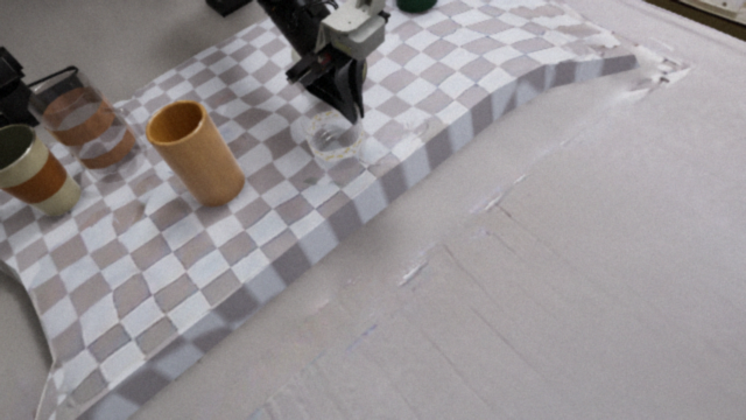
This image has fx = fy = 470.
Q1. Confirm or deny: the tan bamboo cup at (185,128) is wider than 4 in. Format: JSON
A1. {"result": false}

Q2. What's the overall length of the tan bamboo cup at (185,128), in inches? Format: JSON
A2. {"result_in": 5.3}

Q3. The clear mug less wide than 1.9 in? Format: JSON
A3. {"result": false}

Q4. What's the length of the vector from the tan bamboo cup at (185,128) to the clear ribbed cup at (346,139), in inches? Format: JSON
A4. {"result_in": 7.8}

